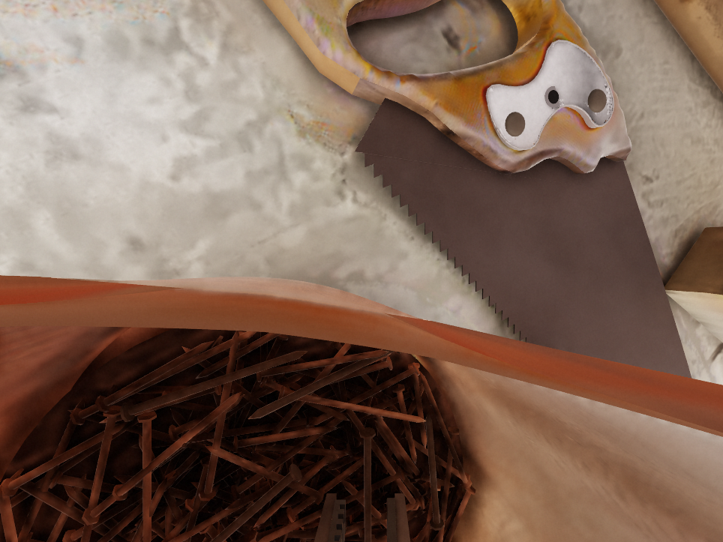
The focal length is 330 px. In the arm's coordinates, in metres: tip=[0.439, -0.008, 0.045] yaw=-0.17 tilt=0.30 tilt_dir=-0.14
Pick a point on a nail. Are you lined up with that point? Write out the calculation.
Nail: pixel (367, 531)
Spot straight below the gripper: (355, 475)
Offset right in the image ~ 0.003 m
Offset up in the image ~ -0.019 m
Image right, in the arm's axes = (cos(yaw), sin(yaw)) = (cos(-0.17), sin(-0.17)) = (0.986, -0.169)
Image up, in the arm's axes = (-sin(yaw), cos(yaw)) = (0.169, 0.986)
Move = offset right * image right + offset up * image up = 0.003 * (0.986, -0.169) + (-0.019) * (0.169, 0.986) = (0.000, -0.019) m
Goal = tip + move = (0.439, -0.008) + (0.000, -0.019) = (0.439, -0.027) m
Distance to move = sqrt(0.000**2 + (-0.019)**2) = 0.019 m
Lined up (within 0.02 m)? 0.019 < 0.02, so yes
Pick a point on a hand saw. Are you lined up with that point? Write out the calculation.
Hand saw: pixel (514, 121)
Spot straight below the gripper: (355, 475)
Offset right in the image ~ 0.079 m
Offset up in the image ~ 0.155 m
Image right, in the arm's axes = (cos(yaw), sin(yaw)) = (cos(-0.17), sin(-0.17)) = (0.986, -0.169)
Image up, in the arm's axes = (-sin(yaw), cos(yaw)) = (0.169, 0.986)
Move = offset right * image right + offset up * image up = 0.079 * (0.986, -0.169) + 0.155 * (0.169, 0.986) = (0.104, 0.139) m
Goal = tip + move = (0.439, -0.008) + (0.104, 0.139) = (0.543, 0.131) m
Distance to move = sqrt(0.104**2 + 0.139**2) = 0.174 m
Lined up (within 0.02 m)? 0.174 >= 0.02, so no
